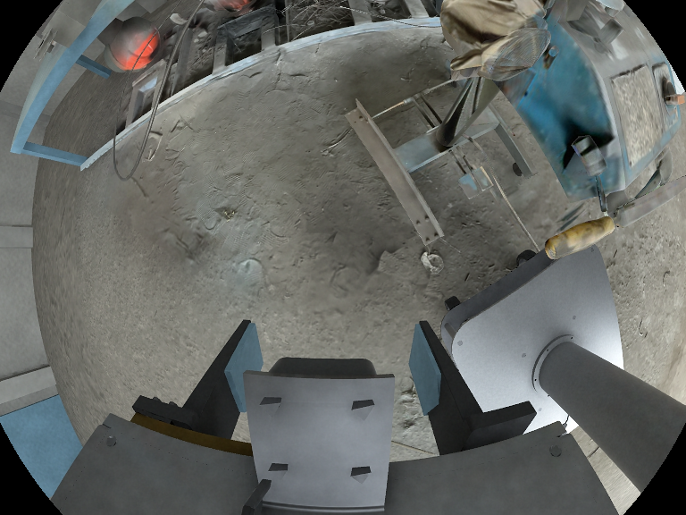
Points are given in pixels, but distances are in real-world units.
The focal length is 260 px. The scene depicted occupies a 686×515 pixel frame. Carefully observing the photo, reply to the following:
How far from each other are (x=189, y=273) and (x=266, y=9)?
1521 millimetres

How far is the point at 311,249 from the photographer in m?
1.069

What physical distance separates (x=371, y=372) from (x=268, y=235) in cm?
111.0

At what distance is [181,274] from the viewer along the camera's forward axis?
47.33 inches

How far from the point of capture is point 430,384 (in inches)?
3.91

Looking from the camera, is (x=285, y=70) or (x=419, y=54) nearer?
(x=419, y=54)

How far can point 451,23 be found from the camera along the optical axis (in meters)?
0.159

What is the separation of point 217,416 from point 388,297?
966 millimetres

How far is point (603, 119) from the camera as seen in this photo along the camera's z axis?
0.464ft

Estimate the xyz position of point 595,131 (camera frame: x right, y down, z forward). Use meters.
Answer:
(0.267, -0.133, 0.162)

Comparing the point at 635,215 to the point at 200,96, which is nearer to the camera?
the point at 635,215

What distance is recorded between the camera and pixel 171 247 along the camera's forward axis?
47.82 inches

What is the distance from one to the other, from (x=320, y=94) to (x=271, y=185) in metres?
0.486

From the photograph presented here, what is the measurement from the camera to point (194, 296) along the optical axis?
1.188 meters

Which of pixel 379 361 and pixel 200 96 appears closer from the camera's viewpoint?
pixel 379 361

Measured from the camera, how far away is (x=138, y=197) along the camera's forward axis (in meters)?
1.275

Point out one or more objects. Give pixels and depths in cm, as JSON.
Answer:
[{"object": "yellow handled file", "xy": [559, 245], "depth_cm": 20.8}, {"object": "machine", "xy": [584, 124], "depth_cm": 17.2}]

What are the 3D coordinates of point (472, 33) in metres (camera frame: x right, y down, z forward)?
(0.118, -0.204, 0.156)
